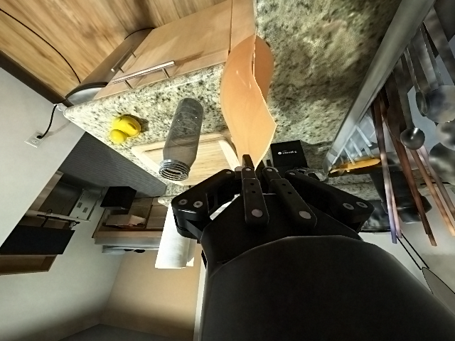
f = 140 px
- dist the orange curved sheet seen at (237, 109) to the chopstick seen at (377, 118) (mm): 277
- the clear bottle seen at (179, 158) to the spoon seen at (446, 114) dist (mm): 372
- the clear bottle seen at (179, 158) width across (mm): 63
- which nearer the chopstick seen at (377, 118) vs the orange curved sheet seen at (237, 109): orange curved sheet
